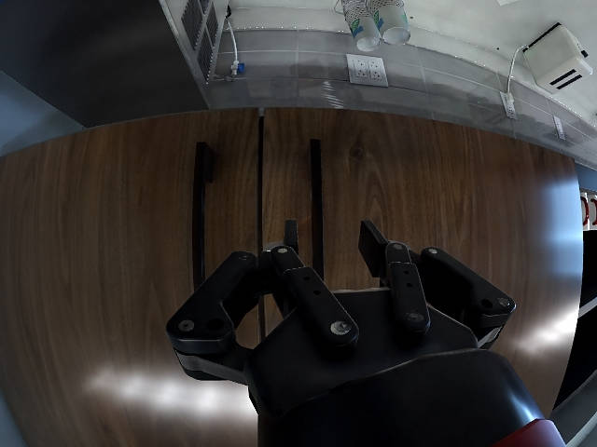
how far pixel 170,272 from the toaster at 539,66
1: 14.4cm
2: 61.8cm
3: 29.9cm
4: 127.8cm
4
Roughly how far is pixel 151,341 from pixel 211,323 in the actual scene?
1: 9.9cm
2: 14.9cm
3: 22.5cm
3
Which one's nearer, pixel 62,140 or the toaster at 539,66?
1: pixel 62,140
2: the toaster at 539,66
1
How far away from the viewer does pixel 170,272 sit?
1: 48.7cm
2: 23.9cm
2
